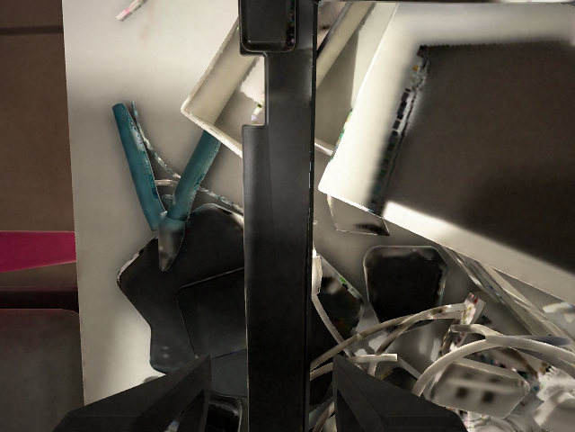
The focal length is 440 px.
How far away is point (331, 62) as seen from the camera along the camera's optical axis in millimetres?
184

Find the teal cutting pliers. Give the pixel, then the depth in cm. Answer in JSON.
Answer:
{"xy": [206, 147], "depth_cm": 24.2}

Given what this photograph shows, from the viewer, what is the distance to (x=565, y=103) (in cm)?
14.3

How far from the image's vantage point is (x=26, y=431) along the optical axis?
394 millimetres

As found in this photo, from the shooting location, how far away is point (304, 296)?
6.34 inches

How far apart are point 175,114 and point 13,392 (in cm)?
31.6

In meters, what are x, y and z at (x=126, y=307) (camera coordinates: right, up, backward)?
(-0.097, -0.055, -0.262)

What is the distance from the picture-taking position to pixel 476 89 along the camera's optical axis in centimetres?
14.5

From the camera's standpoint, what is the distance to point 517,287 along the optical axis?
0.163 meters

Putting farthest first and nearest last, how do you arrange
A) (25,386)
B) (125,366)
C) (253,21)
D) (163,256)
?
1. (25,386)
2. (125,366)
3. (163,256)
4. (253,21)

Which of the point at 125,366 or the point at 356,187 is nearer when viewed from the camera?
the point at 356,187

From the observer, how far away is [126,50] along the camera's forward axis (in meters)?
0.254

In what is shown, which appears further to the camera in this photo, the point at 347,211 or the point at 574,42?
the point at 347,211

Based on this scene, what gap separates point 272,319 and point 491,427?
0.423ft

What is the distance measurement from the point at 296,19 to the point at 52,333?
38.8 centimetres

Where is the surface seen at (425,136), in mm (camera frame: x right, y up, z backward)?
(47, 27, -147)

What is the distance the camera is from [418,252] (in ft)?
0.771

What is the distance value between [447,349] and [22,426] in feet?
1.249
